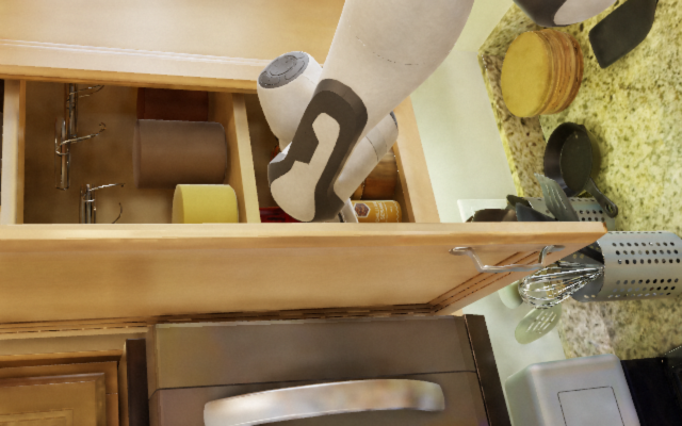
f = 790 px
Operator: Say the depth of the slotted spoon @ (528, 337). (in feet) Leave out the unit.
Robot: 4.3
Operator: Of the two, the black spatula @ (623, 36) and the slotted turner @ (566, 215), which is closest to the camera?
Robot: slotted turner
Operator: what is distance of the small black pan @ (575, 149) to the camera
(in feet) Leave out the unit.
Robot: 5.3
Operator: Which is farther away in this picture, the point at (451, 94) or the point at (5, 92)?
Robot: point at (451, 94)
